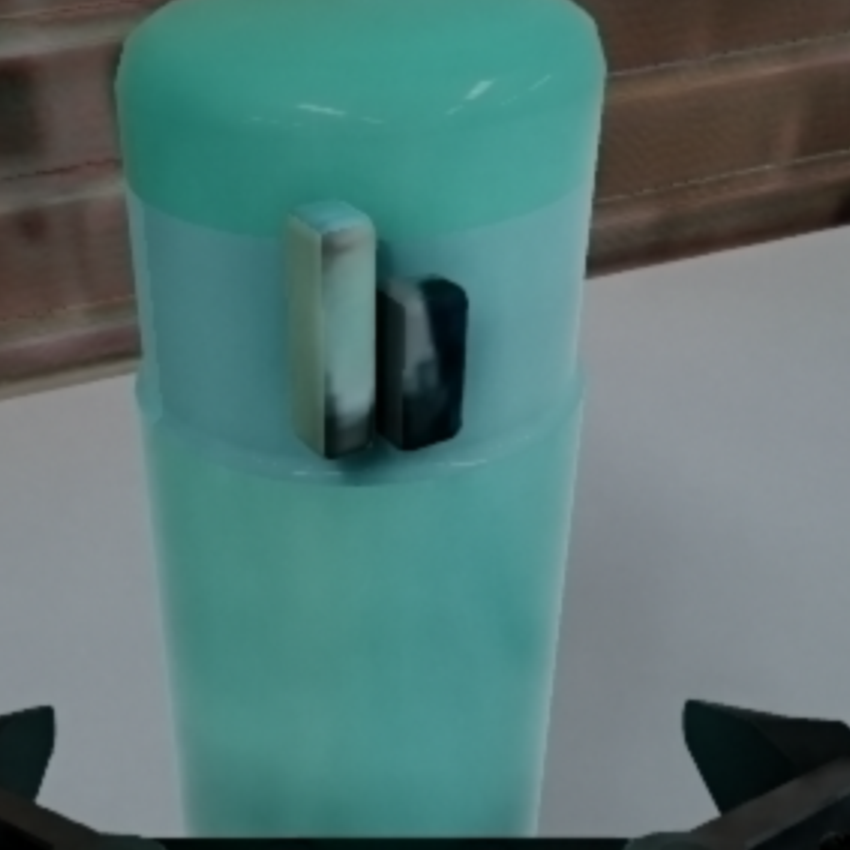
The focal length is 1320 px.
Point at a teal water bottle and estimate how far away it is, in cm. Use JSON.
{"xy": [325, 148], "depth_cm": 14.3}
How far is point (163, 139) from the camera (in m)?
0.154
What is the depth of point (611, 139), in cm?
62.7
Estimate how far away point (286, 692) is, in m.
0.189
